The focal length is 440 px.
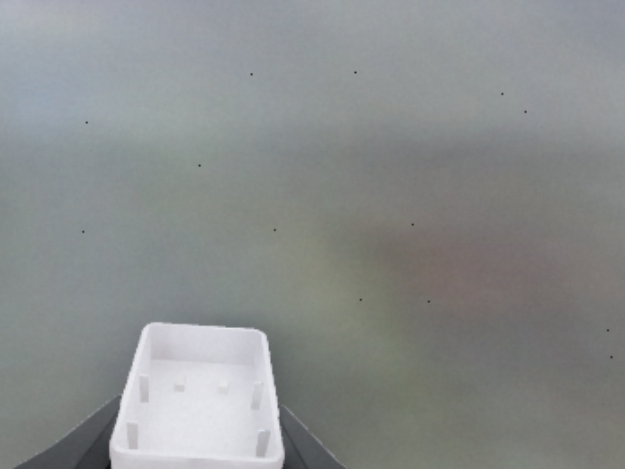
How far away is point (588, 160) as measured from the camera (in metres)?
0.282

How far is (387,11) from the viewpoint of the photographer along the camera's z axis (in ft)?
1.182

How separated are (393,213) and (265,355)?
12.1cm

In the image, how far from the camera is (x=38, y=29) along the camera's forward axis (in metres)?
0.271

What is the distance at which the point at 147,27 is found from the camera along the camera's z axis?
29.4 centimetres

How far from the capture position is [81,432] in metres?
0.071

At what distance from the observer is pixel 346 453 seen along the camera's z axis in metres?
0.141

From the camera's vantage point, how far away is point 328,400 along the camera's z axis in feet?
0.500

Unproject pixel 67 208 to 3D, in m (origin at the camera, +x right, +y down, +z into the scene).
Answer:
(-0.113, -0.010, 0.182)

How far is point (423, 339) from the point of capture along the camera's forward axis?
0.180m

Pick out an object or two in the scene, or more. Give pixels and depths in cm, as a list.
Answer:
- white plug housing (203, 401): 11.3 cm

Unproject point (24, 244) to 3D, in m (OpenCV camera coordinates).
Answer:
(-0.123, 0.005, 0.164)

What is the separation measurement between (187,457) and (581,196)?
241 millimetres
